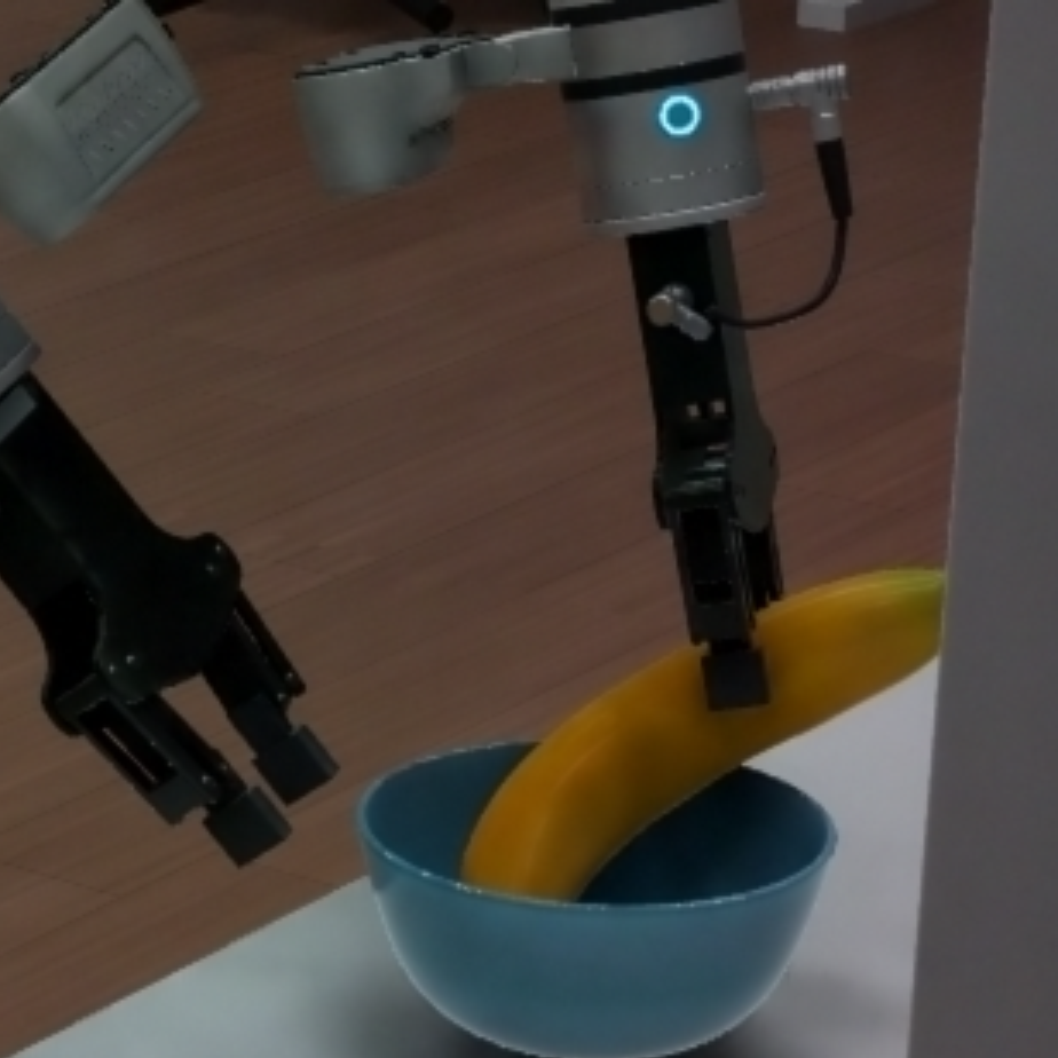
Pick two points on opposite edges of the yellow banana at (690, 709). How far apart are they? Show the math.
Real size ≈ 4.1 cm
Edges: (659, 662), (731, 769)
Apparent size = √((731 − 659)² + (769 − 662)²) = 129 px
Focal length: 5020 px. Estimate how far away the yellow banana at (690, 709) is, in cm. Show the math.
Depth = focal length × real size / apparent size = 5020 × 4.1 / 129 = 159.6 cm
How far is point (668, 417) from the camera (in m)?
1.566
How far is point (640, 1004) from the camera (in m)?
1.518
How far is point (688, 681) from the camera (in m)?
1.579
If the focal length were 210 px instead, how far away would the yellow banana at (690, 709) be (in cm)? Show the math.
Depth = focal length × real size / apparent size = 210 × 4.1 / 129 = 6.7 cm
